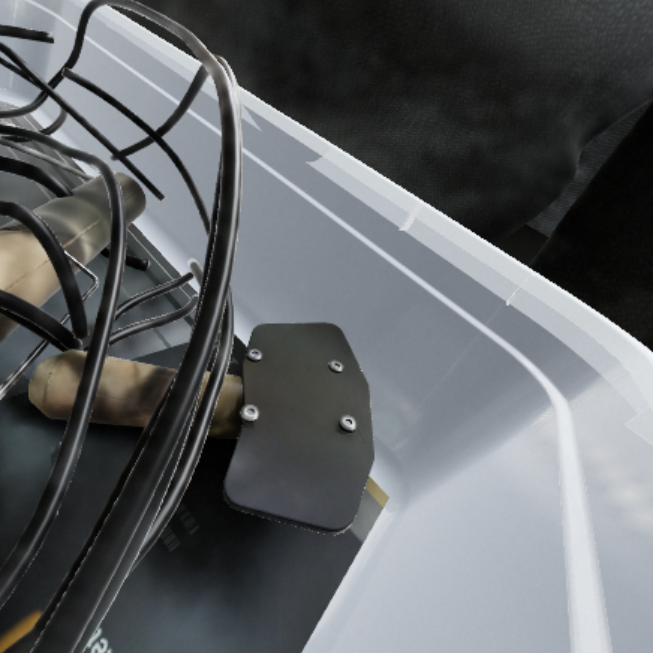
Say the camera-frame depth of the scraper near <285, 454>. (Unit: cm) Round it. 13cm
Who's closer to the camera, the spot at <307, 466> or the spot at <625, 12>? the spot at <307, 466>
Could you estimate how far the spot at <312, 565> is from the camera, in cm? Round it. 14cm
